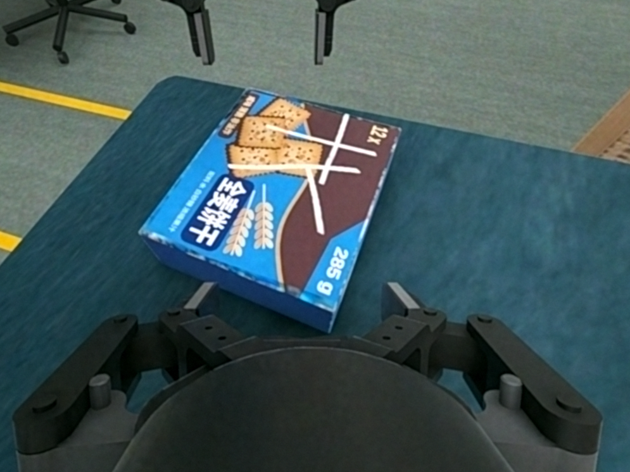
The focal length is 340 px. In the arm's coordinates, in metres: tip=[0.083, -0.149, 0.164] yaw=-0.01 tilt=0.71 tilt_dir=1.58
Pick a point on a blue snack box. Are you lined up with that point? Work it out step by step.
Blue snack box: at (299, 195)
Going straight down, the gripper lands at: (300, 329)
Gap right in the picture ≈ 0.000 m
Gap up in the picture ≈ 0.081 m
Picture right, in the arm's axes = (cos(yaw), sin(yaw)) = (cos(-0.01), sin(-0.01)) = (1.000, -0.010)
Picture up, in the arm's axes = (-sin(yaw), cos(yaw)) = (0.010, 1.000)
Move = gap right * picture right + gap up * picture up = 0.000 * (1.000, -0.010) + 0.081 * (0.010, 1.000) = (0.001, 0.081) m
New position = tip + move = (0.083, -0.149) + (0.001, 0.081) = (0.084, -0.068) m
Distance to move = sqrt(0.001^2 + 0.081^2) = 0.081 m
Lined up (within 0.02 m)? 0.081 >= 0.02, so no
